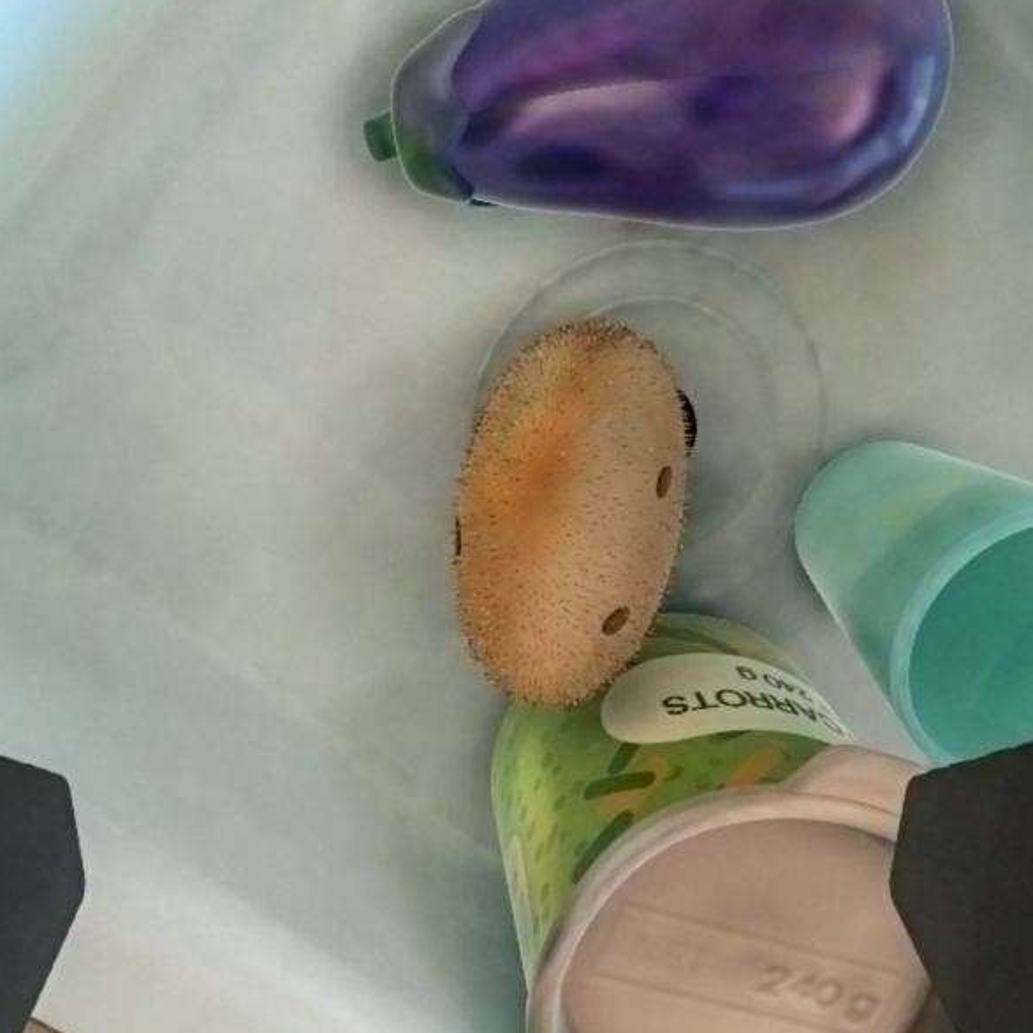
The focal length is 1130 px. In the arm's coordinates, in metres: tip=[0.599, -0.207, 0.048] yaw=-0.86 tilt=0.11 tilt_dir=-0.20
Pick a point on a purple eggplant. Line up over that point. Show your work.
Purple eggplant: at (602, 90)
Where the gripper would land: (423, 463)
Gap right in the picture ≈ 0.021 m
Gap up in the picture ≈ 0.057 m
Picture right, in the arm's axes = (cos(yaw), sin(yaw)) = (cos(-0.86), sin(-0.86)) = (0.652, -0.758)
Picture up, in the arm's axes = (-sin(yaw), cos(yaw)) = (0.758, 0.652)
Move = gap right * picture right + gap up * picture up = 0.021 * (0.652, -0.758) + 0.057 * (0.758, 0.652) = (0.057, 0.021) m
New position = tip + move = (0.599, -0.207) + (0.057, 0.021) = (0.656, -0.186) m
Length of the move = sqrt(0.057^2 + 0.021^2) = 0.061 m
Lined up to begin with (within 0.02 m)? 0.061 >= 0.02, so no
